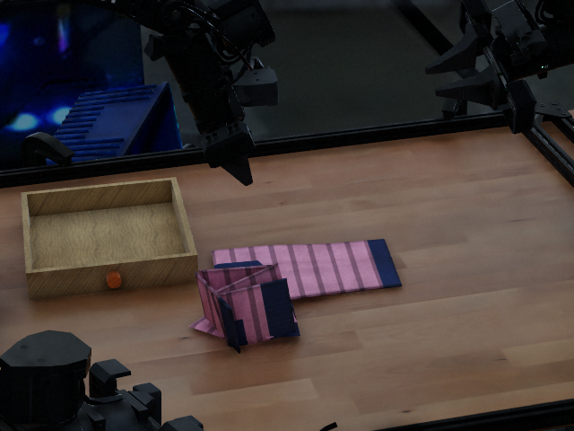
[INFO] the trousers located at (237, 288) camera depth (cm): 179
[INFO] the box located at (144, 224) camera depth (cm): 210
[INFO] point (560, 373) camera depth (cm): 175
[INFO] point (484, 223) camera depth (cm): 208
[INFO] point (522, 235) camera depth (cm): 205
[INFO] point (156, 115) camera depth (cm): 350
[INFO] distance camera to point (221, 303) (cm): 177
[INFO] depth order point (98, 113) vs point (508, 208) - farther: point (98, 113)
